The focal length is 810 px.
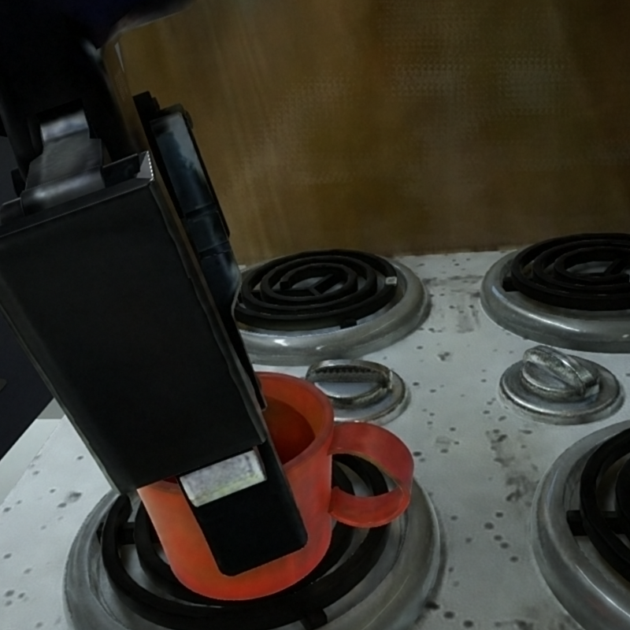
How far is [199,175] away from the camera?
0.171 m

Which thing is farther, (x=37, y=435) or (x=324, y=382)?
(x=37, y=435)

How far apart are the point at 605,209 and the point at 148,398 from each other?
431 millimetres

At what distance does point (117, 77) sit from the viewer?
0.569 ft

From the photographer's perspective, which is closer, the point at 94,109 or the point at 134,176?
the point at 134,176

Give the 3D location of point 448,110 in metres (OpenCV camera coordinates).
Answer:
(0.082, -0.125, 0.493)

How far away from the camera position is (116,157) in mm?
147

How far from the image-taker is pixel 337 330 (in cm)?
42.0

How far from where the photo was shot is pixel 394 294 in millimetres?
452

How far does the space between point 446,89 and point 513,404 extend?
0.220 m

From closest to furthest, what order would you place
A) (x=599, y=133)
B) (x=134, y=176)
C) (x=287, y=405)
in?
(x=134, y=176) < (x=287, y=405) < (x=599, y=133)

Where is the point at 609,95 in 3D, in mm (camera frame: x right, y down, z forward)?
(175, -130, 478)

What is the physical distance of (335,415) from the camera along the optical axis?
0.360 m

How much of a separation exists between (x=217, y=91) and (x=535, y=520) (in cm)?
33.7

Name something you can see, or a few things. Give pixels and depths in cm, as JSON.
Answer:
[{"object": "stove knob", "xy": [548, 382], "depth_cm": 35.4}]

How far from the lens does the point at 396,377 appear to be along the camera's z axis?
0.384m

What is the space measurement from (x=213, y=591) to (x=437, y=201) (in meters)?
0.357

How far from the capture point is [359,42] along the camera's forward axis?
0.481m
